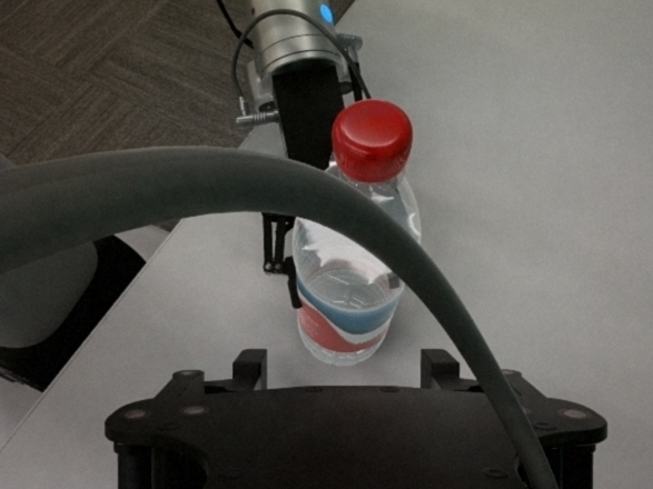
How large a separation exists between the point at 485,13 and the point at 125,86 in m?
1.200

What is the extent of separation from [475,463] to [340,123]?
156 mm

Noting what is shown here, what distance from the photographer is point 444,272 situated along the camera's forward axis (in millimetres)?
441

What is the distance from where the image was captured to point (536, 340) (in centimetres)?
41.6

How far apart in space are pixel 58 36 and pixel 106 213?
6.128ft

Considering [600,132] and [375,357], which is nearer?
[375,357]

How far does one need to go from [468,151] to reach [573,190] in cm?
9.6

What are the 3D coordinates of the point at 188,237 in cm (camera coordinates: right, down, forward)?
(-11.3, -0.6, 45.3)

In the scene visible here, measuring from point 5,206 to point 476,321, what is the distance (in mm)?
429

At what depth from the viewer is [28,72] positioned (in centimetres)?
153.6

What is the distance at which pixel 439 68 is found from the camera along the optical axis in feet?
1.789

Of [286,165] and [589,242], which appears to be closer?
[286,165]

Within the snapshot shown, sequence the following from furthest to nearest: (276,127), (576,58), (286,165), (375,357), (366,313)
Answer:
(576,58)
(276,127)
(375,357)
(366,313)
(286,165)

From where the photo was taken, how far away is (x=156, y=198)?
21 millimetres

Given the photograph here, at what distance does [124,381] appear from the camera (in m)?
0.398

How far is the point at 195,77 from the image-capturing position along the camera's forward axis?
1.538 meters

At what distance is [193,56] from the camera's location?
1.575m

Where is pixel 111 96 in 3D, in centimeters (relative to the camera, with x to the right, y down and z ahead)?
(-58.7, -40.6, 150.1)

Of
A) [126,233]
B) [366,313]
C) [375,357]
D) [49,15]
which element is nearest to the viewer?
[366,313]

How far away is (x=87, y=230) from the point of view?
0.73 inches

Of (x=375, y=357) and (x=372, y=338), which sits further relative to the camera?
(x=375, y=357)

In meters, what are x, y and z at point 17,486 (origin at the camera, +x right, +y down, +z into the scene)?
(-0.204, 0.159, 0.366)

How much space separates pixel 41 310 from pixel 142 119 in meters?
1.010
